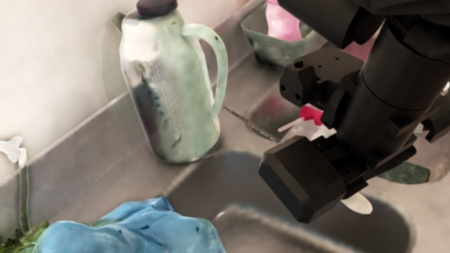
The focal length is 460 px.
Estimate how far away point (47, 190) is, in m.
0.62
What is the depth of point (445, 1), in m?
0.24
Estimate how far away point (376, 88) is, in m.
0.32
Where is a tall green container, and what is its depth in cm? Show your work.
Location: (162, 103)
Endpoints: (129, 91), (227, 71)
Apparent size = √((227 - 129)² + (91 - 71)²) = 100 px
Actual size ≈ 13.6 cm
Distance from the camera = focal length × actual size / apparent size = 460 × 13.6 / 100 = 62.6 cm
